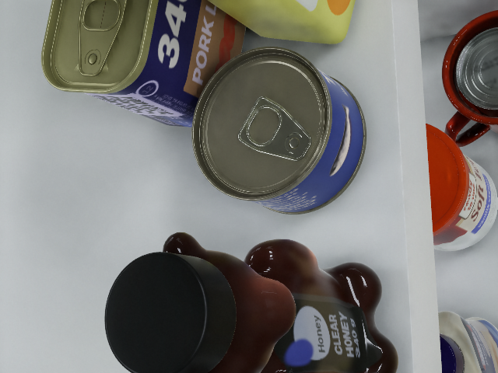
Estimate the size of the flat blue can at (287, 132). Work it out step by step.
Real span ≈ 7.8 cm
Opposite edges: (197, 102), (363, 157)
Span in the image = √((363 − 197)² + (157 − 102)²) = 175 px
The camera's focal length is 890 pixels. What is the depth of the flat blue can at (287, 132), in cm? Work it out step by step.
Depth = focal length × real span ÷ span in the image = 890 × 7.8 ÷ 175 = 39.7 cm
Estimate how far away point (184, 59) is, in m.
0.395
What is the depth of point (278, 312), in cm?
28.8
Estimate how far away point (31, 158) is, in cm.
49.7
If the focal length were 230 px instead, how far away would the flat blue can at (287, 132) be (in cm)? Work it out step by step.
Depth = focal length × real span ÷ span in the image = 230 × 7.8 ÷ 175 = 10.3 cm
